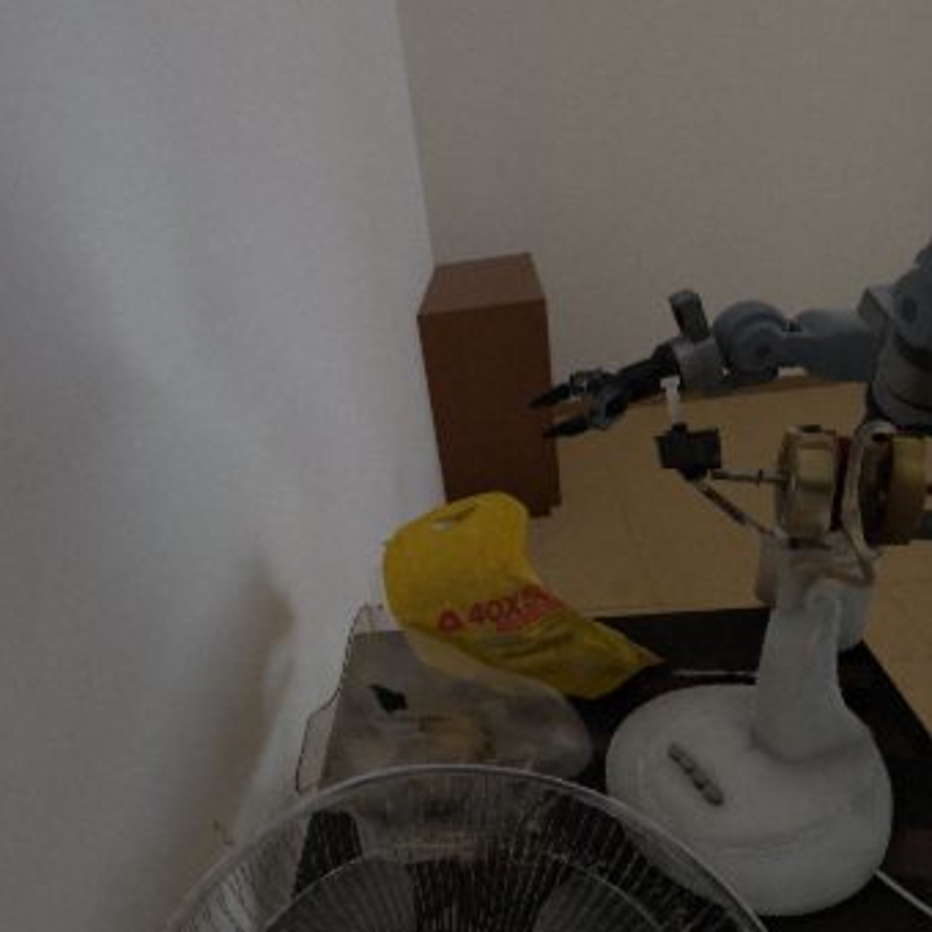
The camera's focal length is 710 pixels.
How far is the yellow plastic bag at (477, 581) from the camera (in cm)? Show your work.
Physical size ≈ 28.3 cm
Edge pixels: (421, 518), (579, 695)
Size in pixels = √((579 − 421)² + (695 − 518)²) = 237 px
Depth = focal length × physical size / size in pixels = 710 × 28.3 / 237 = 84.8 cm
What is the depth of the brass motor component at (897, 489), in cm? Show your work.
Physical size ≈ 7.3 cm
Edge pixels: (896, 545), (899, 436)
Size in pixels = √((899 − 896)² + (545 − 436)²) = 109 px
Depth = focal length × physical size / size in pixels = 710 × 7.3 / 109 = 47.6 cm
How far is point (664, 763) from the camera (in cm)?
63.0
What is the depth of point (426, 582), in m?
0.811
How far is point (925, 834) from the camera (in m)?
0.587
